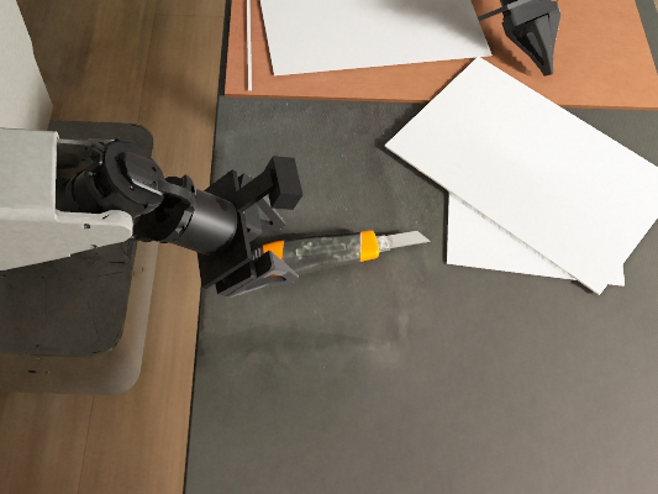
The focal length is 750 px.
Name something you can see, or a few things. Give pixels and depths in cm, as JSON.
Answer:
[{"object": "large white board", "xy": [553, 194], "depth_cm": 88.2}]

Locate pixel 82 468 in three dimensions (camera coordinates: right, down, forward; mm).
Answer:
(-459, 412, 1380)

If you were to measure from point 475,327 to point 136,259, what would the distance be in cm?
74.5

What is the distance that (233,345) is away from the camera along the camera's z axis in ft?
2.524

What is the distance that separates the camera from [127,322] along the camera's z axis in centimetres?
128.9

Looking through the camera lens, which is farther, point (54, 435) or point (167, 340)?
point (167, 340)

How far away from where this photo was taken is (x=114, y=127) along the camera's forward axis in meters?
1.472

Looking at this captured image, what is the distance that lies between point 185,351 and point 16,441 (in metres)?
0.354

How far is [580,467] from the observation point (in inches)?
28.64

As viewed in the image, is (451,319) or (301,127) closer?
(451,319)

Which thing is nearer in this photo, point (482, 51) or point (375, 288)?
point (375, 288)

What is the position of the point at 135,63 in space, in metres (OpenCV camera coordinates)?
(-0.495, -0.468, 1.898)

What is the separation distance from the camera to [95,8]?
6.529 ft

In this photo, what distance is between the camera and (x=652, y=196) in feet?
2.915

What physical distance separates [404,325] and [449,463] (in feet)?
0.490

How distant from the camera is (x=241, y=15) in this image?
100.6cm

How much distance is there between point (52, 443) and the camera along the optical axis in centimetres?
140.0

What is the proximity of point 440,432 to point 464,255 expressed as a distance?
0.206 m
